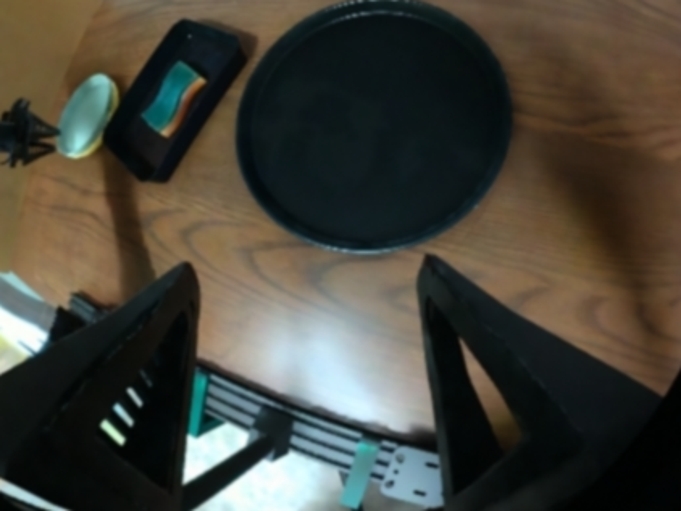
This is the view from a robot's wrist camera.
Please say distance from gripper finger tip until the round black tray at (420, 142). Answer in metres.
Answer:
0.358 metres
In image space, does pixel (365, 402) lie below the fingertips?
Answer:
yes
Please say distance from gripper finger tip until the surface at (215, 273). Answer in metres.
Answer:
0.411 metres
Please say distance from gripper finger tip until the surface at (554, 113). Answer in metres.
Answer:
0.422 metres
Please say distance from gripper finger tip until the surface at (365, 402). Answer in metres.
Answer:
0.356 metres
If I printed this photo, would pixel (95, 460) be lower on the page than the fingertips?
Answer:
yes
